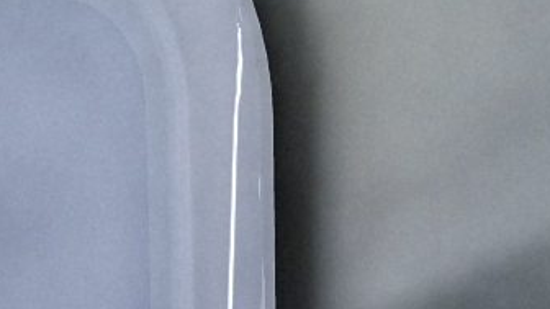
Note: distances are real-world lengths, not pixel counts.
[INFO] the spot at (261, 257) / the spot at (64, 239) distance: 0.034 metres
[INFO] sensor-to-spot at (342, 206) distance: 0.138 metres
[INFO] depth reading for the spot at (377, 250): 0.137 metres
